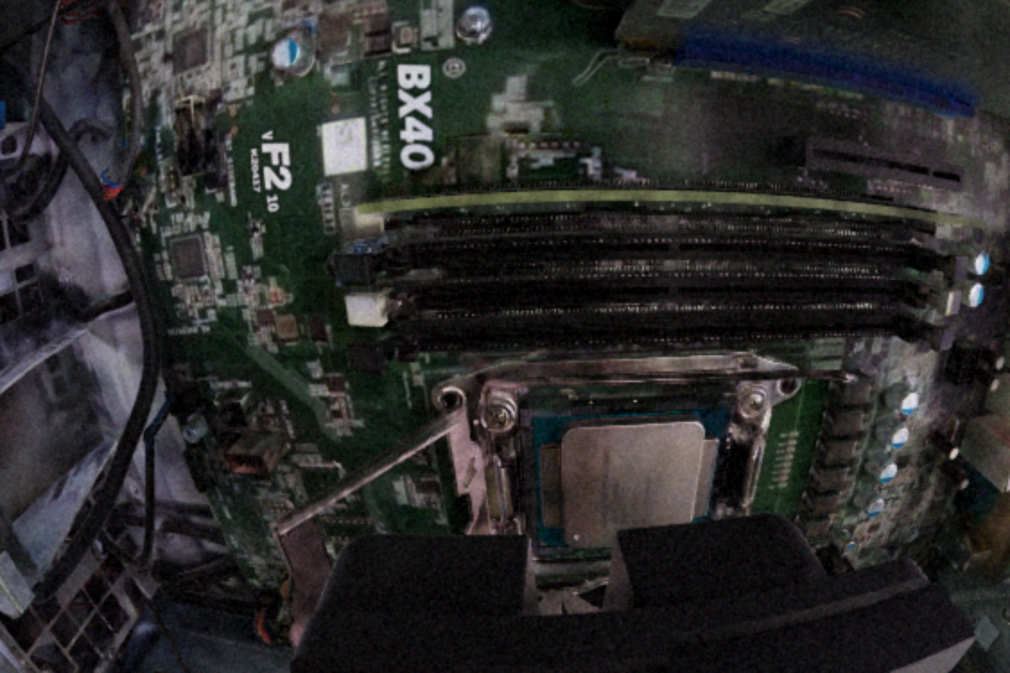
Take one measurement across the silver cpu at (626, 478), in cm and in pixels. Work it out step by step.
Actual size: about 5.1 cm
Endpoints: (536, 484), (715, 474)
Size in the image = sqrt((715 - 536)^2 + (484 - 474)^2) = 179 px
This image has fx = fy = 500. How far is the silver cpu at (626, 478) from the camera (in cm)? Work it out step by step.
Distance from the camera = focal length * actual size / size in the image = 500 * 5.1 / 179 = 14.2 cm
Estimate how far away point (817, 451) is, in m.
0.142
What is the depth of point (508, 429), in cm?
13.0
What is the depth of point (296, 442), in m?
0.135
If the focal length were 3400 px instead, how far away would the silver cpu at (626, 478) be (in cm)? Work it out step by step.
Distance from the camera = focal length * actual size / size in the image = 3400 * 5.1 / 179 = 96.9 cm
